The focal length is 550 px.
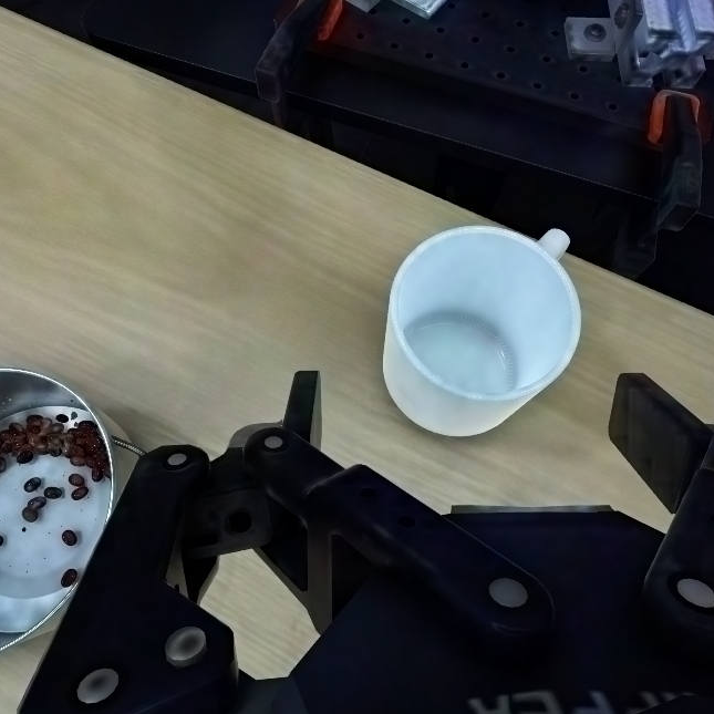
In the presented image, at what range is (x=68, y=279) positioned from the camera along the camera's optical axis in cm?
32.6

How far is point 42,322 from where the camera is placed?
1.040ft

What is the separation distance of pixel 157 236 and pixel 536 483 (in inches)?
10.35

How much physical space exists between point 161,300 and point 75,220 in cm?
8.0

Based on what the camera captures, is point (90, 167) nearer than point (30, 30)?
Yes

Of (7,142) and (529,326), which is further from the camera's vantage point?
(7,142)

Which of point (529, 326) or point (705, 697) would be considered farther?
point (529, 326)

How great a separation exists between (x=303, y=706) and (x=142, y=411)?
10.26 inches

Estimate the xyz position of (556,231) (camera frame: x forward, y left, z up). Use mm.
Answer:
(252, -93, 58)

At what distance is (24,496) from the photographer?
0.28m

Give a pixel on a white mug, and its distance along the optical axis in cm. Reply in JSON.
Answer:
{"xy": [505, 324], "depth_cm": 29.5}

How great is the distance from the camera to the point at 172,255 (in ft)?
1.09

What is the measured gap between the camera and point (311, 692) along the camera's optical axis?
0.217ft

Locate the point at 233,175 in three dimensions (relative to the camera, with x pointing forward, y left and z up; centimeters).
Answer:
(35.2, 8.0, 11.7)

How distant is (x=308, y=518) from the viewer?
9.6 cm

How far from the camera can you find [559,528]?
0.09m

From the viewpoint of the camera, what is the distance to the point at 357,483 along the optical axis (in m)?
0.09

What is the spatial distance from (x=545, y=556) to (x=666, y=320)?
0.28 meters
